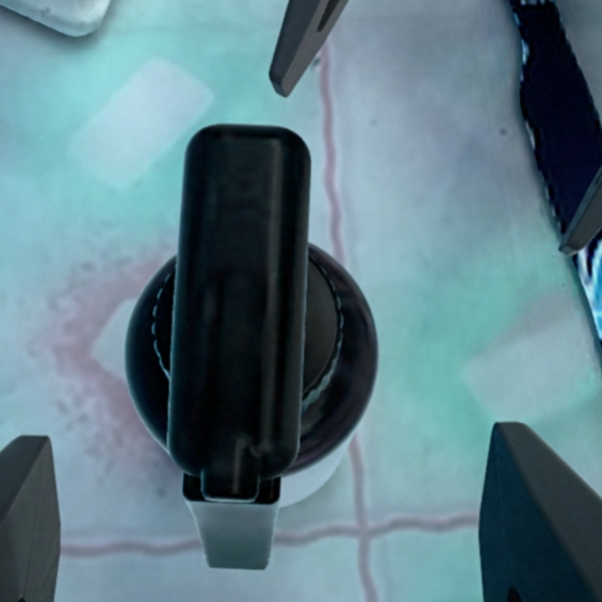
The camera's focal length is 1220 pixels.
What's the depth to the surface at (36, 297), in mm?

311mm

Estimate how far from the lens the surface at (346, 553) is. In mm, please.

298mm

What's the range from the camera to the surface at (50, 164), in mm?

319mm

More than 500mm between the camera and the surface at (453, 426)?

No

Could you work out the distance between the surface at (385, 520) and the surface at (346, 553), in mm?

12mm

